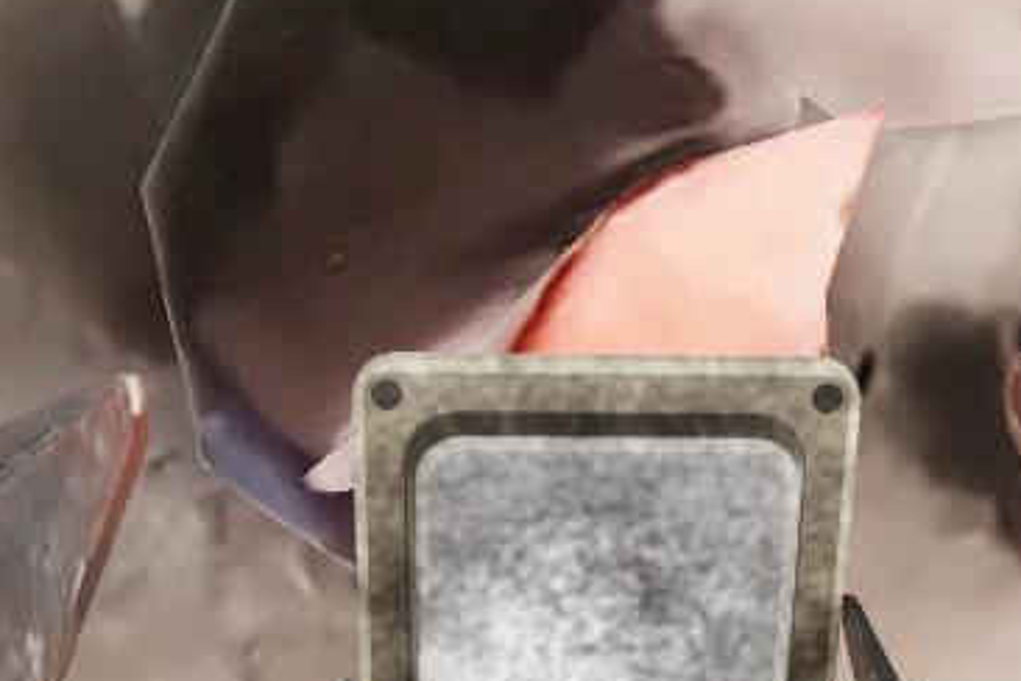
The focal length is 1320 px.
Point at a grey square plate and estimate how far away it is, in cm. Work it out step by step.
Pixel: (581, 634)
Edges: (357, 577), (844, 577)
Size in the image = 844 − 357 = 487 px
True size ≈ 6.5 cm
Distance from the camera = focal length × true size ÷ size in the image = 1320 × 6.5 ÷ 487 = 17.6 cm
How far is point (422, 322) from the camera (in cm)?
29.3
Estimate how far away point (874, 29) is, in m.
0.253
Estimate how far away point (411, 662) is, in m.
0.178
